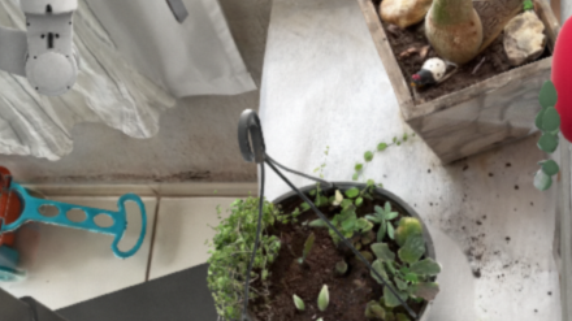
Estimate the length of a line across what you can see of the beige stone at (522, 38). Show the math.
Actual size ~ 4.6 cm
Edges: (504, 38), (546, 38)
Size in the image = 546 - 504 = 42 px
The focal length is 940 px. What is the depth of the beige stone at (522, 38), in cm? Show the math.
Depth = focal length * actual size / size in the image = 940 * 4.6 / 42 = 103.0 cm
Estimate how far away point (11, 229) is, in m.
2.17
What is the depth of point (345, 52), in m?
1.41
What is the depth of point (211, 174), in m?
2.20
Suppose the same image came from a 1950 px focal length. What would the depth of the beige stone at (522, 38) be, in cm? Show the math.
Depth = focal length * actual size / size in the image = 1950 * 4.6 / 42 = 213.6 cm
